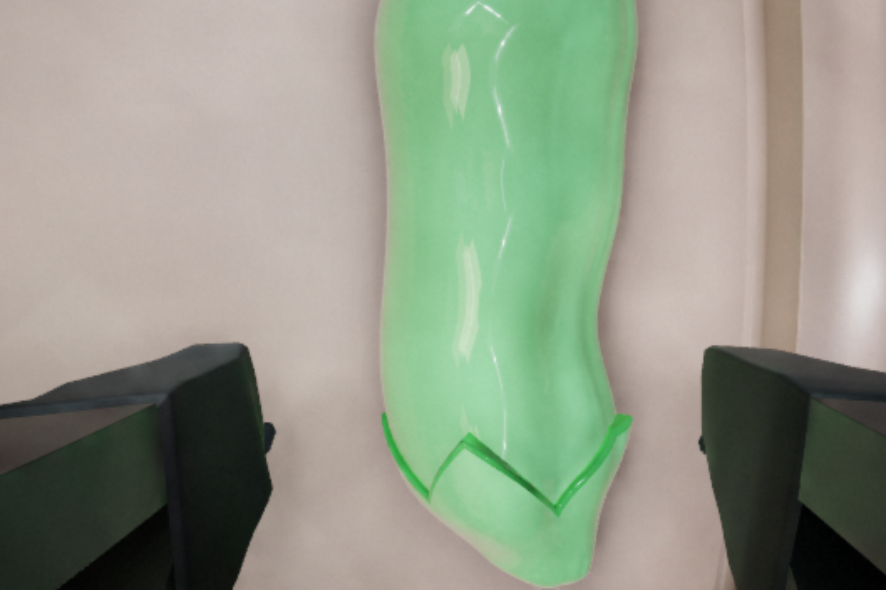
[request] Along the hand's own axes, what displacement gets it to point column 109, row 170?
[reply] Shift 4.6 centimeters left, 2.1 centimeters up and 2.8 centimeters forward.
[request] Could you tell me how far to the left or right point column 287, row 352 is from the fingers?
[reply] 2.5 centimeters left to line up with point column 287, row 352.
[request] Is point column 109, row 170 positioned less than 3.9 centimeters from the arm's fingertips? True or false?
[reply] False.
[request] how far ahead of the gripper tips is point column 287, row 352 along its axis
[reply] 2.8 centimeters or so.
